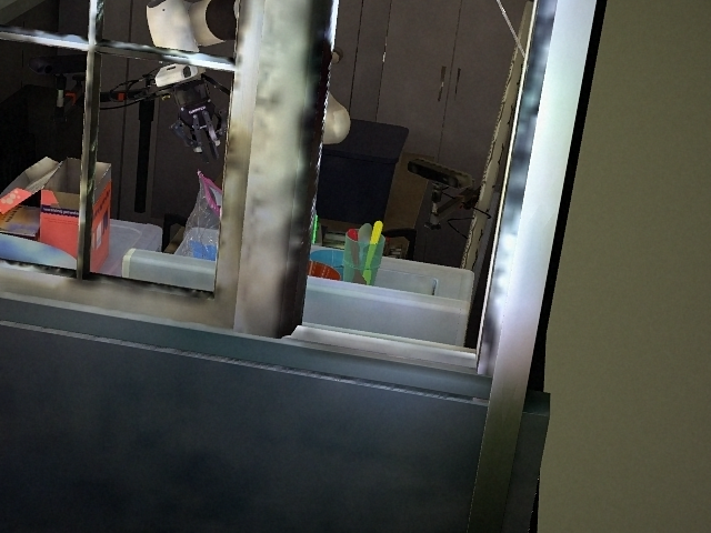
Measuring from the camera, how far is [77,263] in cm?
266.9

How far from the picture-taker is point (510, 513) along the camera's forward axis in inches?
105.51

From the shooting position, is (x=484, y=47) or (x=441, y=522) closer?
(x=441, y=522)

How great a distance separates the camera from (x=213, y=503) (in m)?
2.752

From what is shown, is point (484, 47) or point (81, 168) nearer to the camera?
point (81, 168)

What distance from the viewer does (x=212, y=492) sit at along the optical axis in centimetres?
274.4

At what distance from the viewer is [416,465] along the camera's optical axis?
2.672m

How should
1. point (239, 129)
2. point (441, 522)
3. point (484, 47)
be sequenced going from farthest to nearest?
point (484, 47)
point (441, 522)
point (239, 129)

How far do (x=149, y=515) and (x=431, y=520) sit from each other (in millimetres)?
523

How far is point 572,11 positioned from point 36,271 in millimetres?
1047

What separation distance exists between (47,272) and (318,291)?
0.518m

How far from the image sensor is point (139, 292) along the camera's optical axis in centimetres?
266.5

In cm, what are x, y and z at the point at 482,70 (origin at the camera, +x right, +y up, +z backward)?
(41.4, 63.8, -489.2)

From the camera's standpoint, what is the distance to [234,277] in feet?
8.627

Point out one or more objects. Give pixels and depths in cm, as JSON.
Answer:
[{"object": "green plastic cup", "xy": [360, 272], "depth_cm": 325.1}]

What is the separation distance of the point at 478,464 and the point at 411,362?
0.728 feet

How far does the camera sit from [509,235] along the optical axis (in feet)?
8.249

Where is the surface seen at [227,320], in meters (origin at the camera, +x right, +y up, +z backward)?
(-0.227, -0.095, -2.661)
